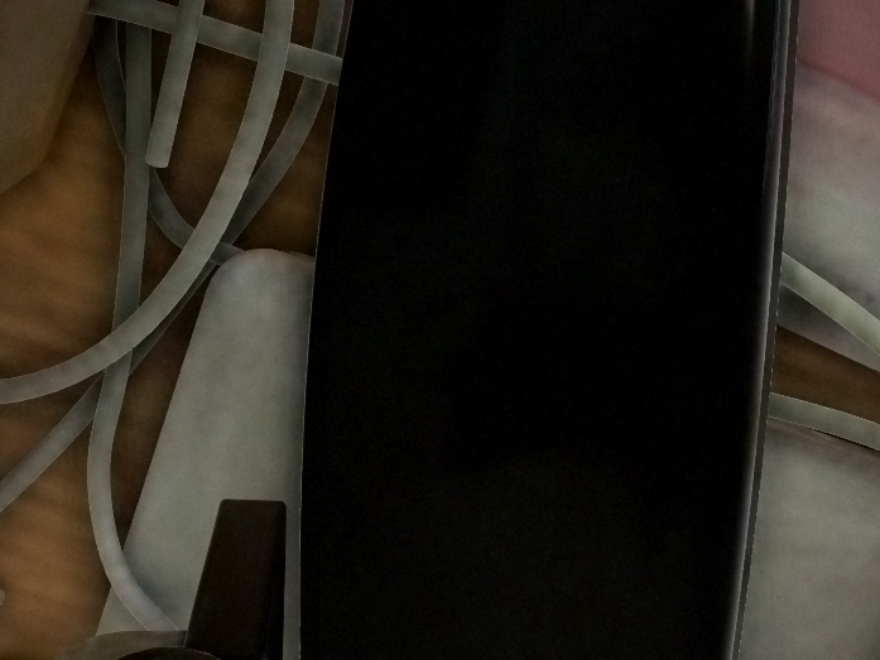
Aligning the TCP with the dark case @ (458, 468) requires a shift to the left.
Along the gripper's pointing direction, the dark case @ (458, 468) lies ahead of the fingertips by 26 mm.
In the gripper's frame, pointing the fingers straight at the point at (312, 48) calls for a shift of 37 mm to the left and 50 mm up.
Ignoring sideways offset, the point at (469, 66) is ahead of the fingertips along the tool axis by 33 mm.
